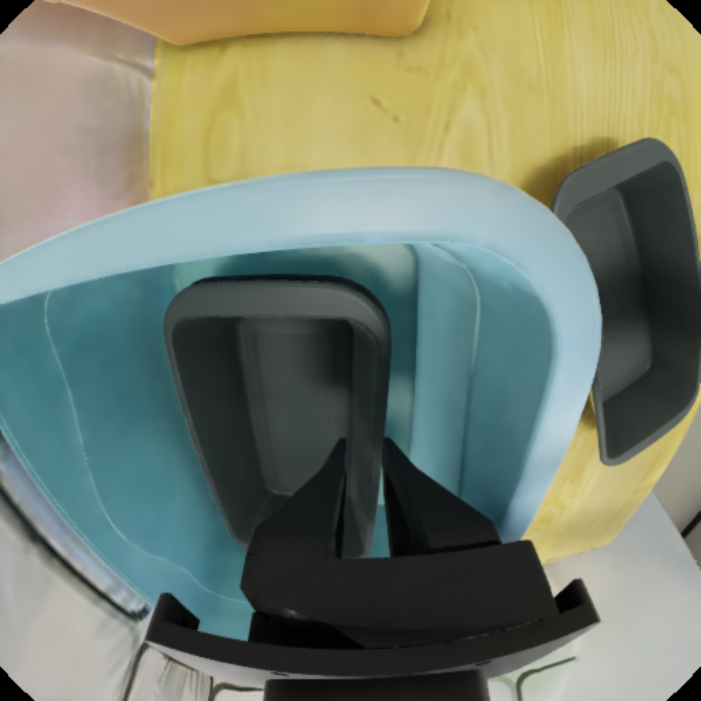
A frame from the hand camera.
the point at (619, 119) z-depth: 14 cm.
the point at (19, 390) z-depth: 9 cm.
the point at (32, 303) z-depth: 9 cm.
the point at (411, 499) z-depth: 8 cm.
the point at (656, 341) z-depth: 21 cm.
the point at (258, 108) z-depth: 17 cm.
